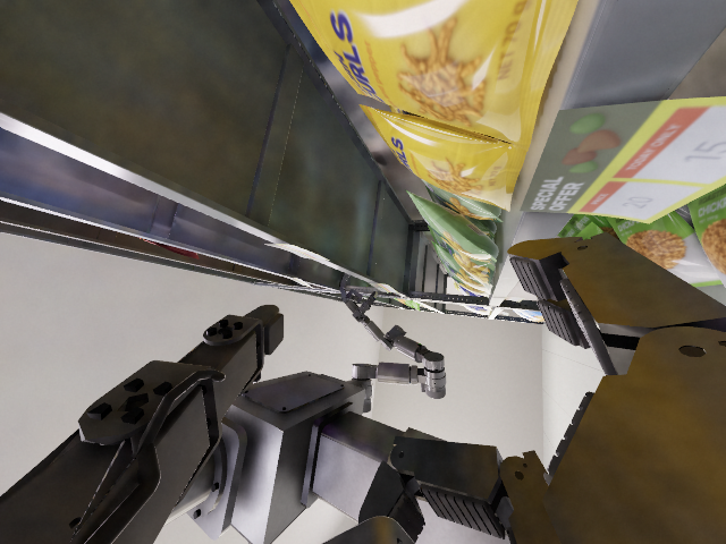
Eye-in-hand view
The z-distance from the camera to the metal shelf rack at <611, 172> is 12.2 cm.
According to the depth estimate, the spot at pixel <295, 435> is 40.5 cm from the camera.
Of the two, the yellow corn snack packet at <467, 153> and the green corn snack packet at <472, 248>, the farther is the green corn snack packet.
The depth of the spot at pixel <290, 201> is 45.2 cm.
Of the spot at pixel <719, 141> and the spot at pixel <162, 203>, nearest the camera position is the spot at pixel <719, 141>.
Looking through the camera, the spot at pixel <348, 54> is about 17.6 cm away.
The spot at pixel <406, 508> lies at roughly 9.9 cm from the camera.
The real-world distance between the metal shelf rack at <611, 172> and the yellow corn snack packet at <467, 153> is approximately 11.9 cm.
